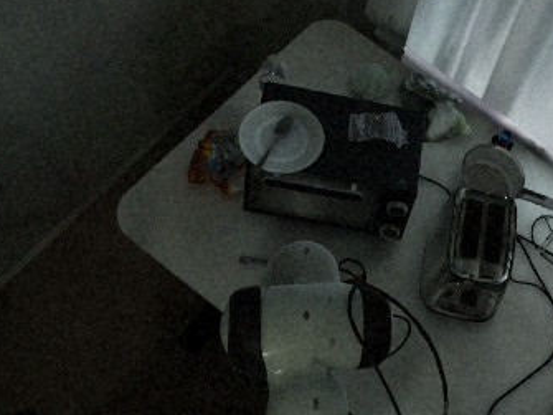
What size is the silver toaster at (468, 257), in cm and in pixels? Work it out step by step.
Physical size ≈ 28.7 cm
Edges: (453, 318), (485, 190)
Size in the image = √((485 − 453)² + (318 − 190)²) = 132 px
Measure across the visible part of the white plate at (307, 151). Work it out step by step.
Physical size ≈ 17.8 cm
Edges: (237, 137), (325, 137)
Size in the image = 325 − 237 = 88 px
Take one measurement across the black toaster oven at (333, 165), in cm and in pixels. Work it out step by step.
Physical size ≈ 28.8 cm
Edges: (323, 224), (347, 95)
Size in the image = √((347 − 323)² + (224 − 95)²) = 131 px
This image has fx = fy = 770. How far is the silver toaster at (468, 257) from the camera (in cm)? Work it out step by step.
Distance from the camera = focal length × physical size / size in the image = 770 × 28.7 / 132 = 167.4 cm
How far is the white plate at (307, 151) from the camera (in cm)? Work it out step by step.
Distance from the camera = focal length × physical size / size in the image = 770 × 17.8 / 88 = 155.8 cm
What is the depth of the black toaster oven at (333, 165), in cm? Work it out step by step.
Distance from the camera = focal length × physical size / size in the image = 770 × 28.8 / 131 = 169.3 cm
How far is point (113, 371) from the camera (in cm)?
225.9
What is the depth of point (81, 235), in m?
2.425
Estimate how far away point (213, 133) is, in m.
1.701
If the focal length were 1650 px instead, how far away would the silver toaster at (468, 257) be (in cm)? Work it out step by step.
Distance from the camera = focal length × physical size / size in the image = 1650 × 28.7 / 132 = 358.8 cm
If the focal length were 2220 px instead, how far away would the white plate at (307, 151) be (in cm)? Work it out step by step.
Distance from the camera = focal length × physical size / size in the image = 2220 × 17.8 / 88 = 449.0 cm
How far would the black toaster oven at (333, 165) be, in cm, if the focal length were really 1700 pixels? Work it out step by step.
Distance from the camera = focal length × physical size / size in the image = 1700 × 28.8 / 131 = 373.7 cm
